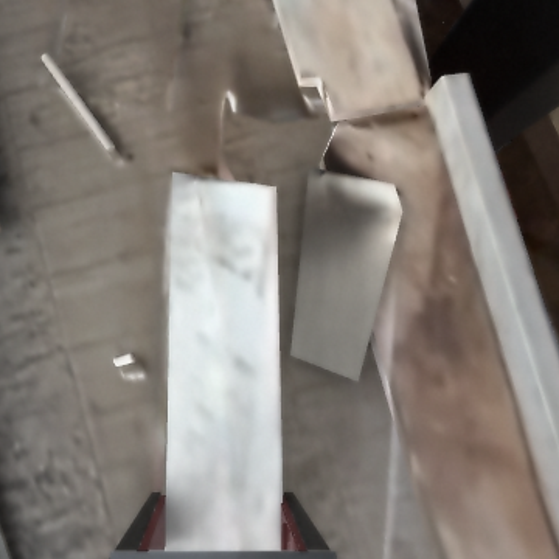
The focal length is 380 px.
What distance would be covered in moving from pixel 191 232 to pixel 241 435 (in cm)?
9.5

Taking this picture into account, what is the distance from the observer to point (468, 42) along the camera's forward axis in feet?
2.078

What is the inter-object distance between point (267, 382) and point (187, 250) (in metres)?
0.070

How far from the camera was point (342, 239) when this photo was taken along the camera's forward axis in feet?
0.695

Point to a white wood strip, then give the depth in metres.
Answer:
(244,458), 0.161 metres

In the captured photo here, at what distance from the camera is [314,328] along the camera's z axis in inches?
8.14

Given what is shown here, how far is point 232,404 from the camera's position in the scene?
164 mm

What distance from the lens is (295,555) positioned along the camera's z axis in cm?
4.3

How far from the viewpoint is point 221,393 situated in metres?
0.164

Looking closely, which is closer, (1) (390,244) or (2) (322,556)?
(2) (322,556)

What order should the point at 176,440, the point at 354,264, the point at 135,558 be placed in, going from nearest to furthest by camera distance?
the point at 135,558, the point at 176,440, the point at 354,264

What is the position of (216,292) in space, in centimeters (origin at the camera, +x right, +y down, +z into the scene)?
(-3.1, 0.7, 17.0)

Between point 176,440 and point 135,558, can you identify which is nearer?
point 135,558

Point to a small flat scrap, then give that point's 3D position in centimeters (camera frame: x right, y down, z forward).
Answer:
(347,311), at (3.2, 1.8, 20.7)

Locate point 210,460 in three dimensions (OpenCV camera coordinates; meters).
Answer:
(-0.033, 0.082, 0.160)

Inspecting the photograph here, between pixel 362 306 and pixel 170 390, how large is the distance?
0.353 feet

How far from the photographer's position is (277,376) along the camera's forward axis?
0.167 metres

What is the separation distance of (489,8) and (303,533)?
683 millimetres

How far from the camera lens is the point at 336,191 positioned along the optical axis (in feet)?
0.705
